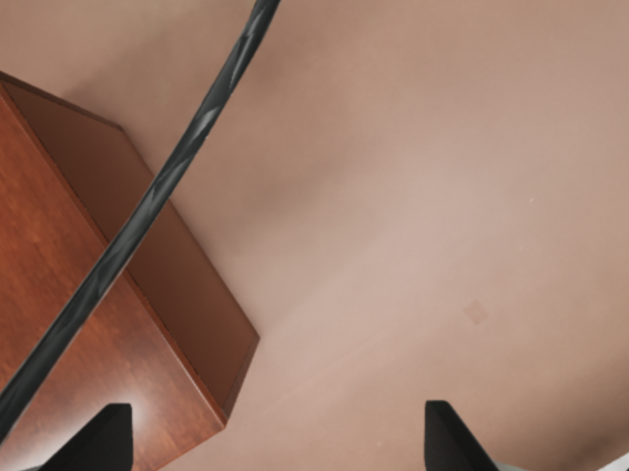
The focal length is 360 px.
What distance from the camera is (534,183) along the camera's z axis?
0.491 meters

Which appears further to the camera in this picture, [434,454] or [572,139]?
[572,139]

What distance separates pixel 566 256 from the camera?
49.9cm

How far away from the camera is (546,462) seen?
51.8cm

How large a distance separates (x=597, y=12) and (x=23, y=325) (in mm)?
727

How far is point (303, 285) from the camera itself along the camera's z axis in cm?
49.7

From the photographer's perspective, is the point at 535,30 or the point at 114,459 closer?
the point at 114,459

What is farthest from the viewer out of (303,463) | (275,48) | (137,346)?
(303,463)

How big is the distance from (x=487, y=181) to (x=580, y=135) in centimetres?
13.6

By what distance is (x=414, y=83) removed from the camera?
480mm

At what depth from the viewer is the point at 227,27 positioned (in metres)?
0.472

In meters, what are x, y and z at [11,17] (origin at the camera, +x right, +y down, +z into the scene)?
(-0.398, -0.287, 0.468)

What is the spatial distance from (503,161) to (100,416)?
52.2 centimetres

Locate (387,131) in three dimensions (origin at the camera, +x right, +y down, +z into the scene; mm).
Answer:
(98, -139, 484)

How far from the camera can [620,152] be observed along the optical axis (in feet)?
1.607

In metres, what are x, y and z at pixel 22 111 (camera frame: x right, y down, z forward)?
(-0.235, -0.100, 0.286)

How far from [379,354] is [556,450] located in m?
0.288

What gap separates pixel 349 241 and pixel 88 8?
0.461 metres

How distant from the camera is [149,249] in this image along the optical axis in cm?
34.8

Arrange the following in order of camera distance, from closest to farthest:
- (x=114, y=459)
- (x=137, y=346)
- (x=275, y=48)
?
1. (x=114, y=459)
2. (x=137, y=346)
3. (x=275, y=48)

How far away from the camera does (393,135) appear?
0.485 m

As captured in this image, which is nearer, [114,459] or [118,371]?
[114,459]

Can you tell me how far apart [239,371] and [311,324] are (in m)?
0.148
